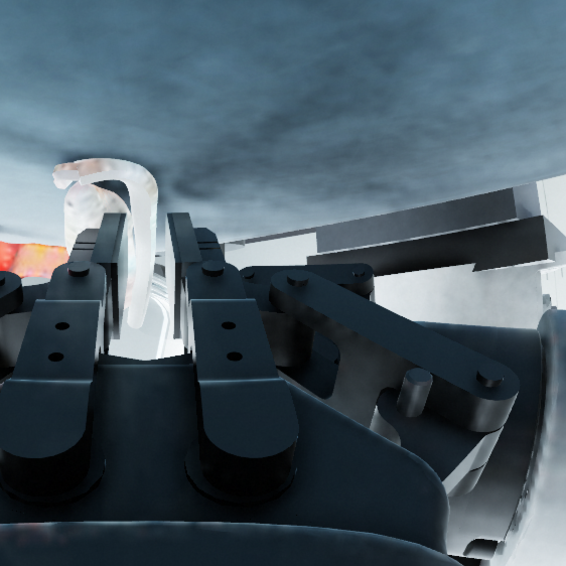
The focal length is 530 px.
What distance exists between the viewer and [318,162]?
5.55 inches

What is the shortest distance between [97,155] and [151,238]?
0.048 m

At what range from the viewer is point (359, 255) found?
36.5 centimetres

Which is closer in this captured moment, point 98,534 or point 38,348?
point 98,534

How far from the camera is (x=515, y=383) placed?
3.49 inches

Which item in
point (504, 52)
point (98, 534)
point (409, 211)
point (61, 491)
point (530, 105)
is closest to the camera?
point (98, 534)

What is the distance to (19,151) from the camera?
11.3cm

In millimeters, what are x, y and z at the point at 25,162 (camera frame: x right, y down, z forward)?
(-66, -30, 122)

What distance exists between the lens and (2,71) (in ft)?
0.236

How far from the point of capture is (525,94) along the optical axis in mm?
102

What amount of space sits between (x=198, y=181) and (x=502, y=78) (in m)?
0.091

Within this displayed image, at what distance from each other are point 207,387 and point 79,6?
0.054 meters

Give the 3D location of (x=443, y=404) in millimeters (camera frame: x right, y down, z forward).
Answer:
(29, 22, 91)

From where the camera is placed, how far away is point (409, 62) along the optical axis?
0.277 feet

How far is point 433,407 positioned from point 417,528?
3.2cm

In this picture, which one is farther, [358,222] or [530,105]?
[358,222]

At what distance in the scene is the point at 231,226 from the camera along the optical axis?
0.231 m

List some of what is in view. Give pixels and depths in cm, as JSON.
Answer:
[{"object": "curved whitish strip", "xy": [140, 185], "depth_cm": 13.4}]
